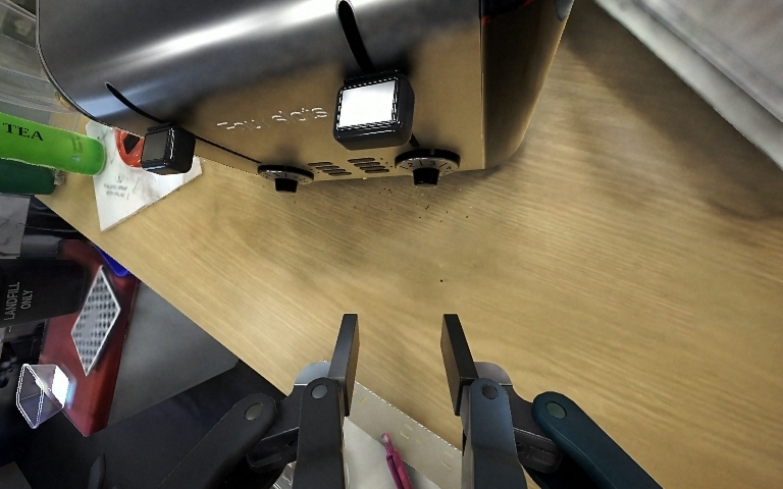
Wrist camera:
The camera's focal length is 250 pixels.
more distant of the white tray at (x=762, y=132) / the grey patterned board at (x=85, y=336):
The grey patterned board.
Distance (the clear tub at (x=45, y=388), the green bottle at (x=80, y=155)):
0.896 m.
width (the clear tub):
0.161 m.
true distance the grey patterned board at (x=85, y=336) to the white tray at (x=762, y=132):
1.382 m.
